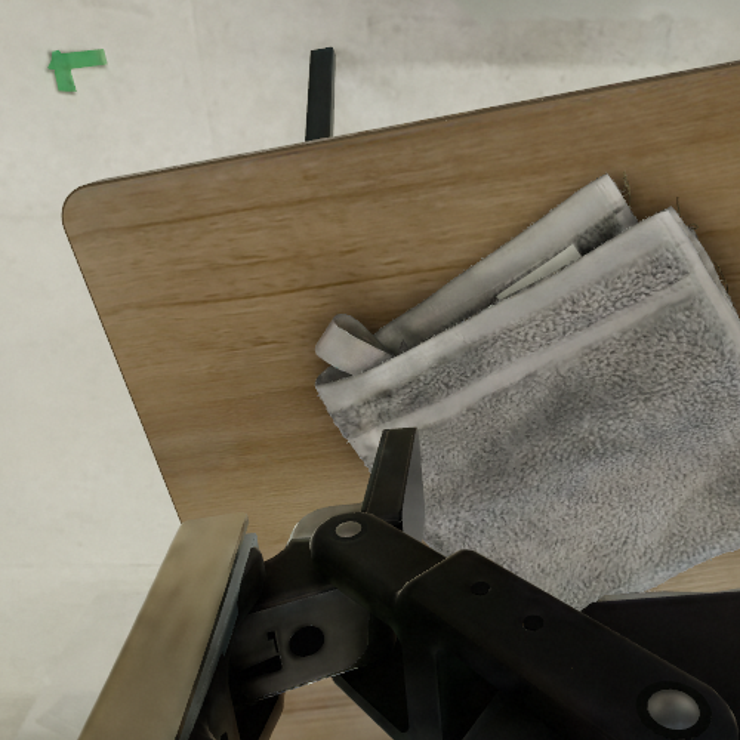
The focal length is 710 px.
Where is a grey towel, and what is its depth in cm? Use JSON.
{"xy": [641, 443], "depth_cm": 31.4}
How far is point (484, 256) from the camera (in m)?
0.308
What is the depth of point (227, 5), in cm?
91.7
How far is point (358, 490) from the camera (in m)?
0.352
